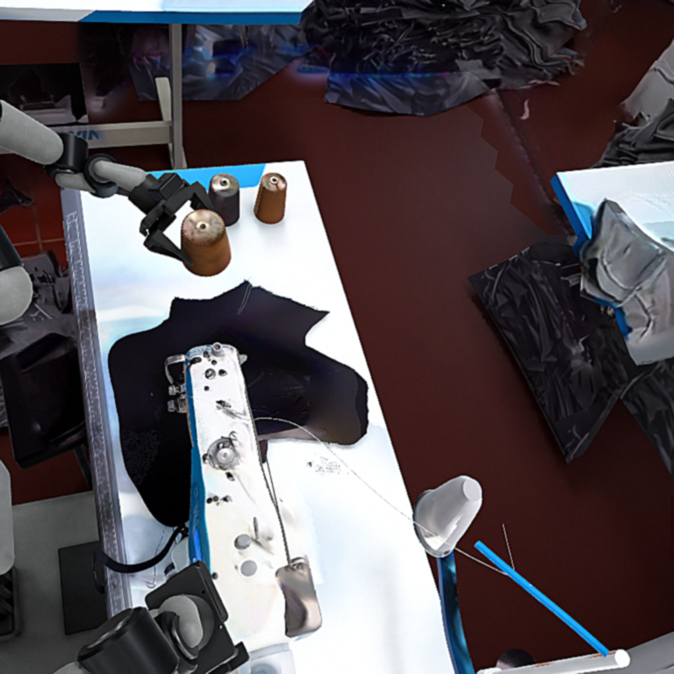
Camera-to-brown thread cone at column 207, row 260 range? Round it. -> Maybe 115 centimeters.
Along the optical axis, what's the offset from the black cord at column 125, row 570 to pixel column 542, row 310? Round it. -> Estimated 117 centimeters.
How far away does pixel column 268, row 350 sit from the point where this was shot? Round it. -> Around 140 centimeters.
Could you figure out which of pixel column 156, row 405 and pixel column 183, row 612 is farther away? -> Pixel column 156, row 405.
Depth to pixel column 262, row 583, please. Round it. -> The camera is 98 centimeters from pixel column 262, row 583.
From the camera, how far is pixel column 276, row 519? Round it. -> Pixel column 276, row 519 sits about 103 centimeters away.
